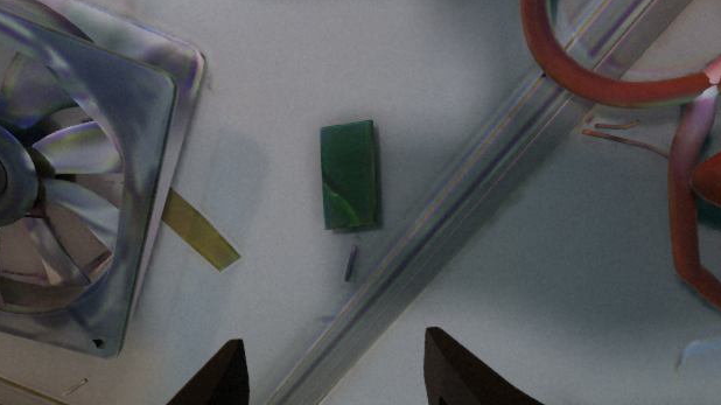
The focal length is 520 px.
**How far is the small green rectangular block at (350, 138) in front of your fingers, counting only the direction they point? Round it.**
approx. 10cm

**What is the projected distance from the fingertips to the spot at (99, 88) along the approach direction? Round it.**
approx. 8cm

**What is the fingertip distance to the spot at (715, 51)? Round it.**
approx. 18cm

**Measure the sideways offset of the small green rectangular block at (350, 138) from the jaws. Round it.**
right: 1cm

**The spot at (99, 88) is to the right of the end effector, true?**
no

